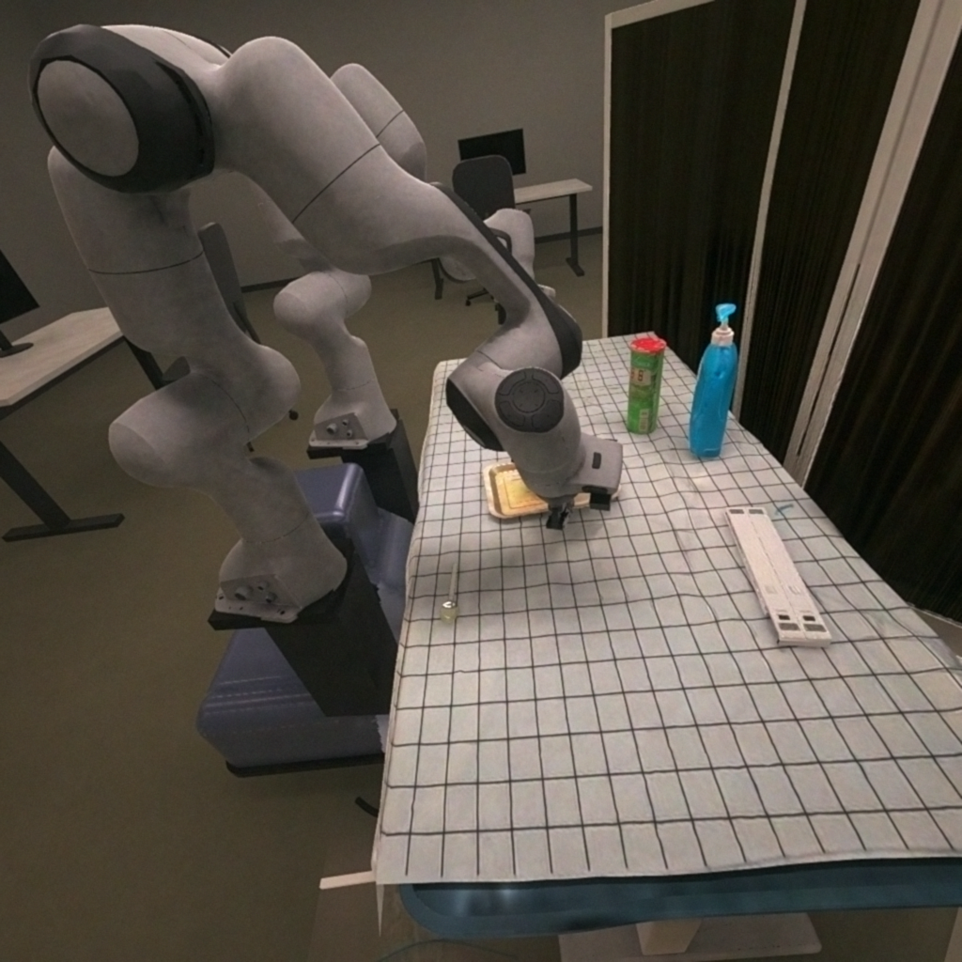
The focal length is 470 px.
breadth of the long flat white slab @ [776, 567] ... 71 millimeters
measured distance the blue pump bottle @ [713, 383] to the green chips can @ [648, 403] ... 167 millimeters
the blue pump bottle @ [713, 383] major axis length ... 219 millimeters
